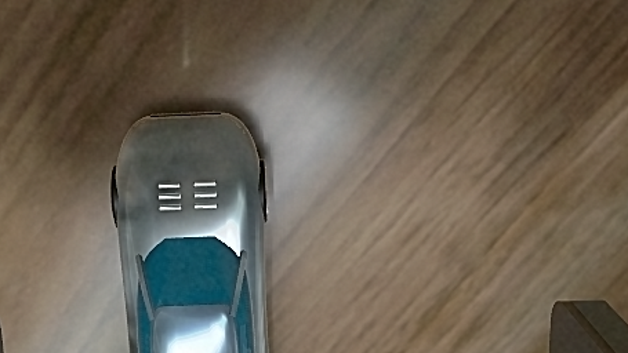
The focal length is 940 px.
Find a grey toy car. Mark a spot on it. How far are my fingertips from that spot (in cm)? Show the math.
Where the fingertips would meet: at (276, 348), depth ≈ 15.4 cm
Grey toy car: at (198, 280), depth ≈ 19.5 cm
Forward = object depth − fingertip depth = 19.5 − 15.4 = 4.1 cm
Right of the fingertips ≈ -1.6 cm
Down from the fingertips ≈ -0.6 cm
Distance = √(forward² + right² + down²) = √(4.1² + (-1.6)² + (-0.6)²) = 4.4 cm
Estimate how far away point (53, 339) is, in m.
0.218
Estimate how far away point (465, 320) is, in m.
0.218
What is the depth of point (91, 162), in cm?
20.8
